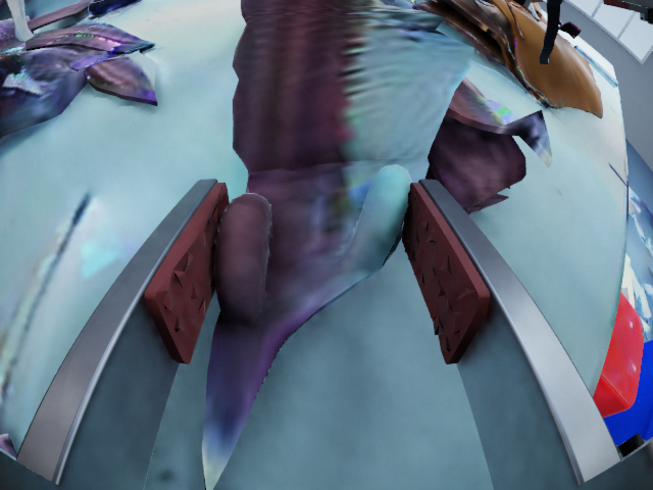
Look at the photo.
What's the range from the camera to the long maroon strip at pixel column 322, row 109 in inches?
3.5
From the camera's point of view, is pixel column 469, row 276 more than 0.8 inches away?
Yes.
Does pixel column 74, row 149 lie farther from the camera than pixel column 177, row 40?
No.
